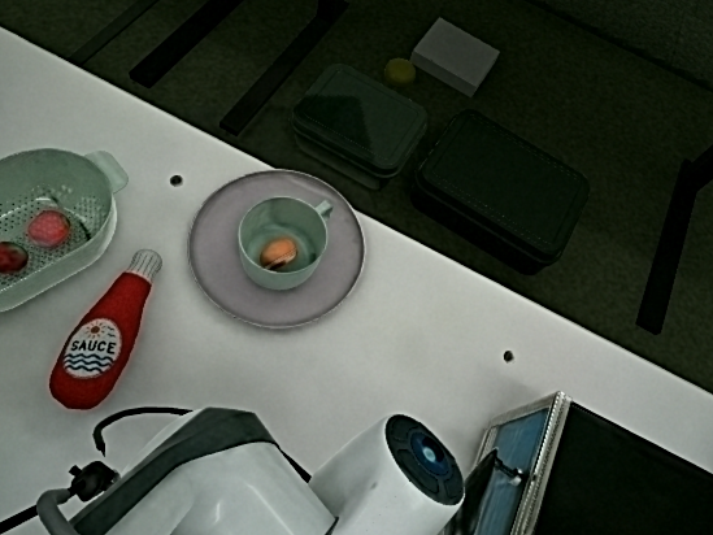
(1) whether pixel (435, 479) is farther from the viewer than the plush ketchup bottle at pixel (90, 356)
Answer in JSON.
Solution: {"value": false}
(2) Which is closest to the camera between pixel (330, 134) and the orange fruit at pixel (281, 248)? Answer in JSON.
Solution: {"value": "orange fruit at pixel (281, 248)"}
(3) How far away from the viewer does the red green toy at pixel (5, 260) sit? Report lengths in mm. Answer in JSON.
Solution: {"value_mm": 846}
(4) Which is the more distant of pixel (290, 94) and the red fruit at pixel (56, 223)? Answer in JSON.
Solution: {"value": "pixel (290, 94)"}
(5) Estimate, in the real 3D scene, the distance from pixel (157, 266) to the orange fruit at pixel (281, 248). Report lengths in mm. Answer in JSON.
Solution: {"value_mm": 174}
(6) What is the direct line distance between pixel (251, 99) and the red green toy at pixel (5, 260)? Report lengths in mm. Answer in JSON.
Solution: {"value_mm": 1045}
